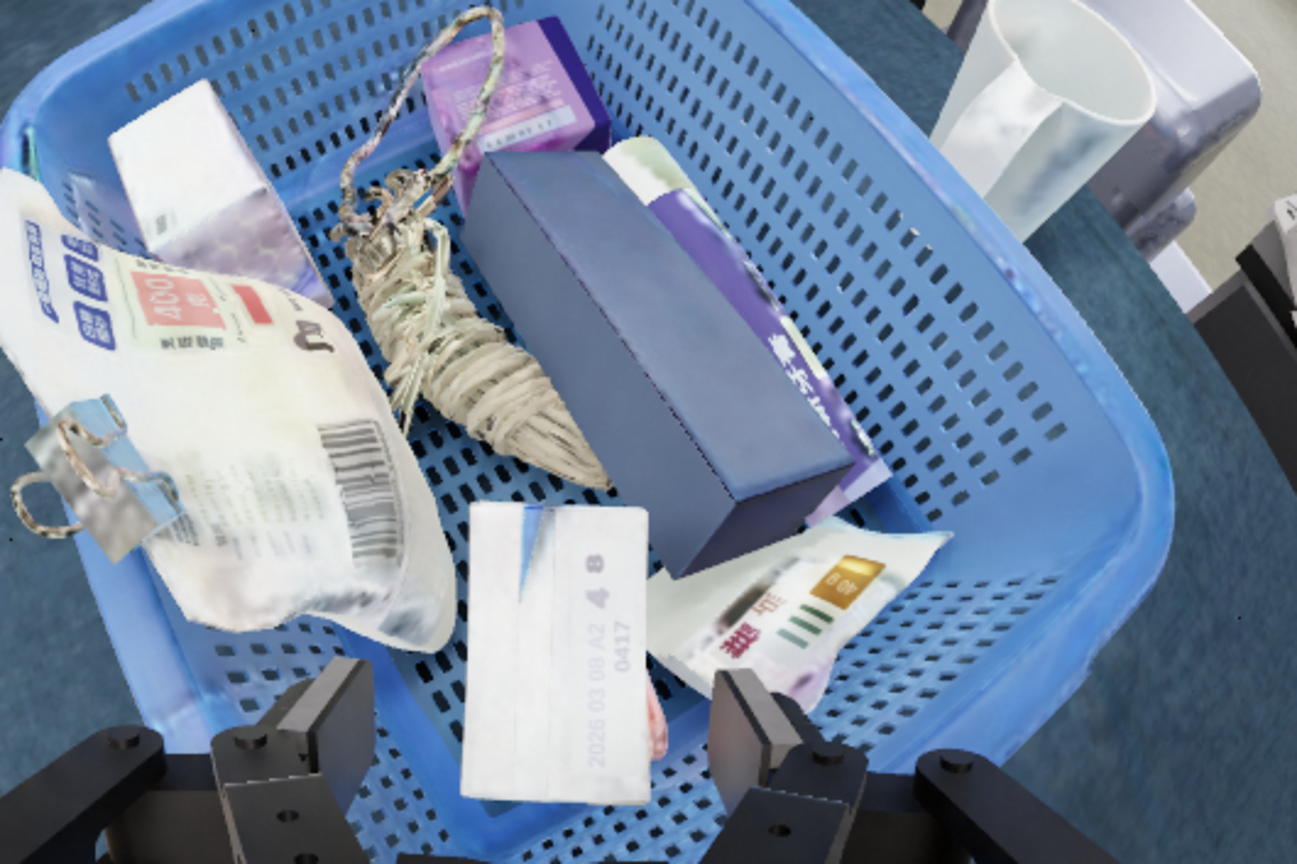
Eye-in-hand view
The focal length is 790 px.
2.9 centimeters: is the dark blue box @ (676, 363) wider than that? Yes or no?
yes
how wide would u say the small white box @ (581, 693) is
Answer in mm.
For the small white box @ (581, 693), the width is 37 millimeters.
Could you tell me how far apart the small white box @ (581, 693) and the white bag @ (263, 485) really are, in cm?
The 3D distance between the small white box @ (581, 693) and the white bag @ (263, 485) comes to 8.7 centimeters.
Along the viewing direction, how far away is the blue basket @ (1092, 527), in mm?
The blue basket @ (1092, 527) has a depth from the camera of 196 millimeters.
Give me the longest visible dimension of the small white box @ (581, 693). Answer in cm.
The estimate for the length of the small white box @ (581, 693) is 6.3 centimeters.
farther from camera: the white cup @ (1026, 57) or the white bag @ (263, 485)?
Ranking the white cup @ (1026, 57) and the white bag @ (263, 485) by depth, the farther comes out as the white cup.
